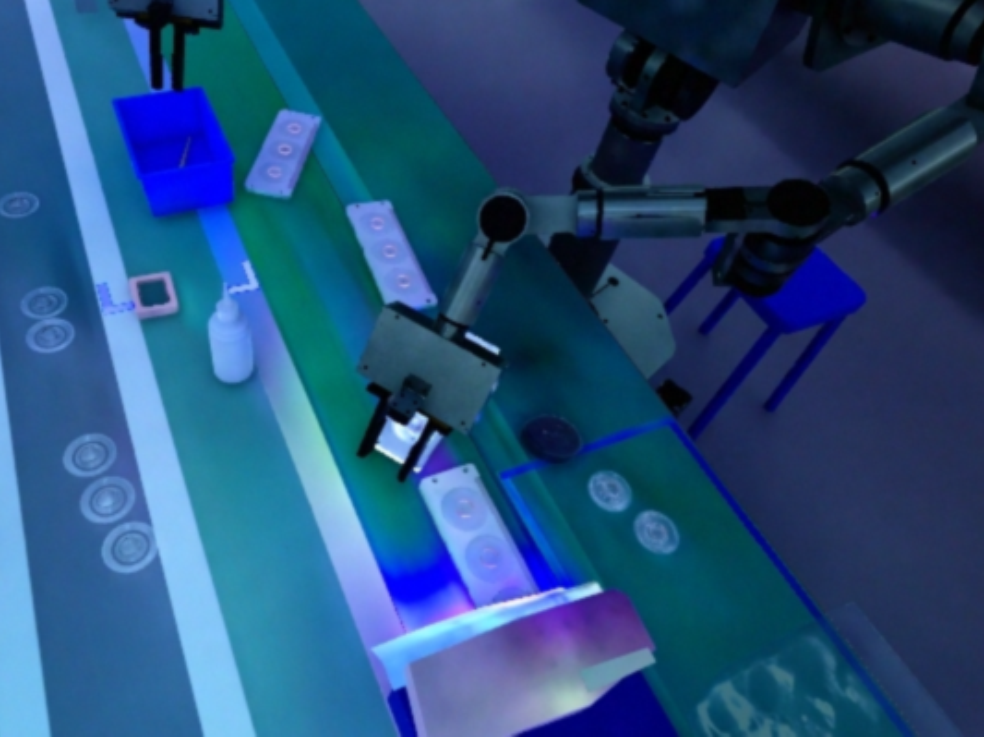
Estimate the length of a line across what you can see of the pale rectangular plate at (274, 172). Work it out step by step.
True size: about 7.7 cm
Edges: (262, 145), (304, 162)
Size in pixels = sqrt((304 - 262)^2 + (162 - 145)^2) = 45 px
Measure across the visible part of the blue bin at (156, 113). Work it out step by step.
True size: about 14.3 cm
Edges: (131, 163), (222, 134)
Size in pixels = sqrt((222 - 131)^2 + (163 - 134)^2) = 96 px
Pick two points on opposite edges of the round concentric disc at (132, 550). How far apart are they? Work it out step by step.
True size: about 5.4 cm
Edges: (112, 530), (147, 565)
Size in pixels = sqrt((147 - 112)^2 + (565 - 530)^2) = 49 px
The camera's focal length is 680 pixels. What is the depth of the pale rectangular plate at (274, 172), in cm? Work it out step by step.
Distance = focal length * true size / size in pixels = 680 * 7.7 / 45 = 116.4 cm
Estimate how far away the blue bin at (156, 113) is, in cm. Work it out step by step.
Distance = focal length * true size / size in pixels = 680 * 14.3 / 96 = 101.3 cm
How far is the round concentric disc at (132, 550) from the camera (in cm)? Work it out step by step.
Distance = focal length * true size / size in pixels = 680 * 5.4 / 49 = 74.9 cm
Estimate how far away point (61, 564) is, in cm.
68.2
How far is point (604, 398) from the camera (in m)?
0.909
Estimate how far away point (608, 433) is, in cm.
87.5
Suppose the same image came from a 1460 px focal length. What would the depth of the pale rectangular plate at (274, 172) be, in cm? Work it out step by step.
Distance = focal length * true size / size in pixels = 1460 * 7.7 / 45 = 249.8 cm
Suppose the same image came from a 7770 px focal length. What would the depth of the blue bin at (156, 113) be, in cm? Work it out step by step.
Distance = focal length * true size / size in pixels = 7770 * 14.3 / 96 = 1157.4 cm
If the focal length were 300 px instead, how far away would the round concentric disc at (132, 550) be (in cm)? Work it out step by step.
Distance = focal length * true size / size in pixels = 300 * 5.4 / 49 = 33.1 cm
